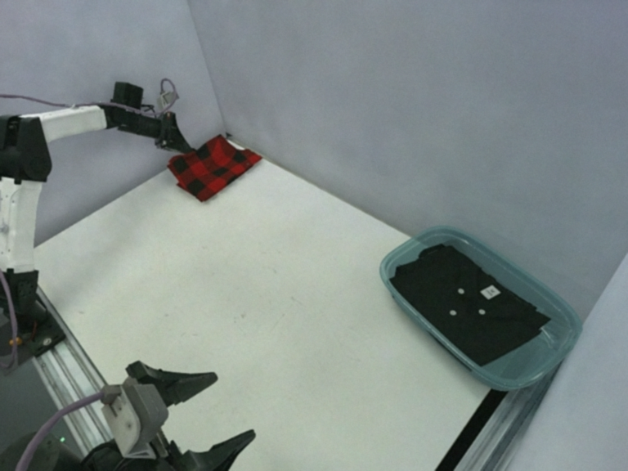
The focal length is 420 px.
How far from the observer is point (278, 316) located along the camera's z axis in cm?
90.1

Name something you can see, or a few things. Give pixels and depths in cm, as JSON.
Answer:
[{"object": "blue plastic bin", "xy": [498, 371], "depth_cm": 75.7}]

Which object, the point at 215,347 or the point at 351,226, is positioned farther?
the point at 351,226

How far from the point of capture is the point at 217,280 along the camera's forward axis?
992 millimetres

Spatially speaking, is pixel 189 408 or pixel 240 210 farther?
pixel 240 210

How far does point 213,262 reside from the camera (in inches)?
40.61

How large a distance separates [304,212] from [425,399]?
56.2 centimetres

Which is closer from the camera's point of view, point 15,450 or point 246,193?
point 15,450

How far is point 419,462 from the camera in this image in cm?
67.5

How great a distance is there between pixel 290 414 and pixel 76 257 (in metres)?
0.731

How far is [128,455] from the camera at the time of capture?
0.381 m

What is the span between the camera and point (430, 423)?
2.338 ft

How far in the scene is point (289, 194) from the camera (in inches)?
46.34

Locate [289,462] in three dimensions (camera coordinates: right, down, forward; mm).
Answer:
(-40, 378, 698)

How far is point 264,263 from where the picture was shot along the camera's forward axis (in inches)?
39.73

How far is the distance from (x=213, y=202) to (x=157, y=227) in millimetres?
167

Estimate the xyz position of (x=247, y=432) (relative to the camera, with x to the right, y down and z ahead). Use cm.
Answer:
(-8.0, 23.6, 50.1)

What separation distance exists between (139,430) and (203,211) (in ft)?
2.777
